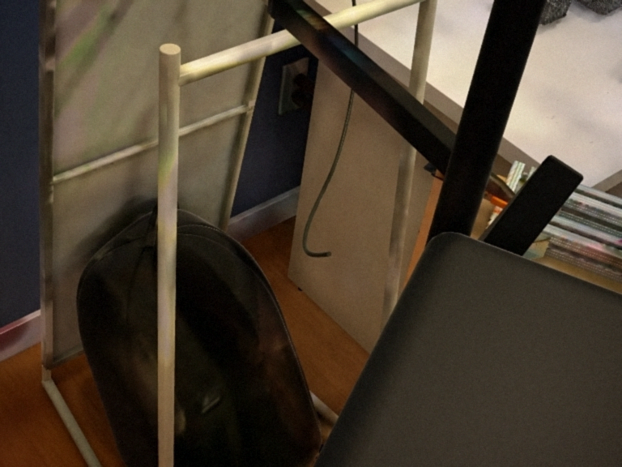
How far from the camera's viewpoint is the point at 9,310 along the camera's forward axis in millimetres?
1845

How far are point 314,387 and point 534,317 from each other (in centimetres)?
119.6

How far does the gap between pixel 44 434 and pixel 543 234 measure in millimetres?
1077

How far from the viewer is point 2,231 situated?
1.708m

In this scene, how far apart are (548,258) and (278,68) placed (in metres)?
0.943

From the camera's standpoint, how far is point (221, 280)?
159.9 centimetres

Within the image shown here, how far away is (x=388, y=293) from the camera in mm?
1514

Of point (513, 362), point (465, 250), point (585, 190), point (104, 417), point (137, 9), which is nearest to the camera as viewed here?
point (513, 362)

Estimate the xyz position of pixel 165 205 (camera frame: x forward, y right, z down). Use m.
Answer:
(1.059, -0.159, -0.031)

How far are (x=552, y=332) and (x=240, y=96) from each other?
0.916m

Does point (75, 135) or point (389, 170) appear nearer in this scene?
point (75, 135)

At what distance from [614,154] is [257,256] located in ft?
3.245

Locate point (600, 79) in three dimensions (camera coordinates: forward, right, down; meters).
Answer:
(1.535, 0.460, -0.245)

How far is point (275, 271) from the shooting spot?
216.7 cm

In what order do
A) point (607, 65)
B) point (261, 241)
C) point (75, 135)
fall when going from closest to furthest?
point (75, 135), point (607, 65), point (261, 241)

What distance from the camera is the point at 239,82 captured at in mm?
1553

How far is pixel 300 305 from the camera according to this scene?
6.896 ft

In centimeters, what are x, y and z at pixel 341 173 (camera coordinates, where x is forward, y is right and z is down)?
(183.7, 5.8, -11.3)

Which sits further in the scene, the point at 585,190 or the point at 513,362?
the point at 585,190

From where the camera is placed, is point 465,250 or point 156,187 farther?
point 156,187

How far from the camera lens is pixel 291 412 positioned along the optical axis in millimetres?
1731

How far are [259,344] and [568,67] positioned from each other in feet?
2.238

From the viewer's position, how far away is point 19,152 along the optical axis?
63.91 inches
